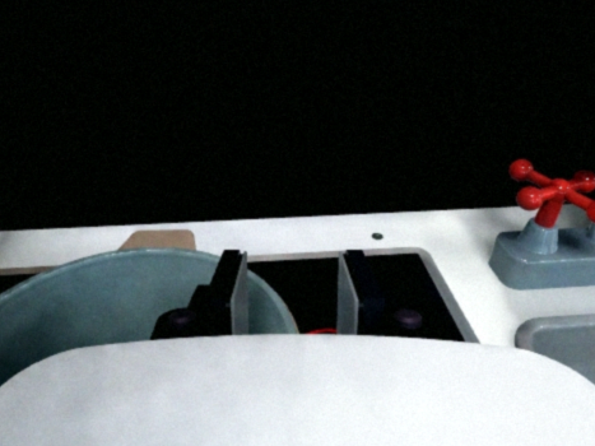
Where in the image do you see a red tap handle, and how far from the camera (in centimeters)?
(547, 205), 26.1 centimeters

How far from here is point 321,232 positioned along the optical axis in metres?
0.324

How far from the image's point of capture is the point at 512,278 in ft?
0.899

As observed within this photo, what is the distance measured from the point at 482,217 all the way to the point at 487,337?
0.122 m

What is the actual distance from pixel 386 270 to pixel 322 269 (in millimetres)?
38

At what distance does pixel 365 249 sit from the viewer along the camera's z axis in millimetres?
308

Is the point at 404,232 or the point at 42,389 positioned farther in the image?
the point at 404,232

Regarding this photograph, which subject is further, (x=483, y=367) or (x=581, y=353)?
(x=581, y=353)

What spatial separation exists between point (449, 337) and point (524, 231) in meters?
0.084

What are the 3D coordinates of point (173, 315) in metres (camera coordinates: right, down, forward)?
(-0.028, 0.021, 0.107)

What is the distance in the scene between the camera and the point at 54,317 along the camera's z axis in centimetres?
19.5

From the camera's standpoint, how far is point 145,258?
201 millimetres

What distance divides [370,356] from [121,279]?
0.159 metres

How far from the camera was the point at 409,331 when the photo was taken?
0.104 m

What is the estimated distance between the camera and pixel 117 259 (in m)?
0.198

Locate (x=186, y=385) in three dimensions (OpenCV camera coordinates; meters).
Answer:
(-0.015, 0.022, 0.065)

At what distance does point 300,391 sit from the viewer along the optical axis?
63 millimetres

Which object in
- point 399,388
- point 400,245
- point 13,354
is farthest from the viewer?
point 400,245
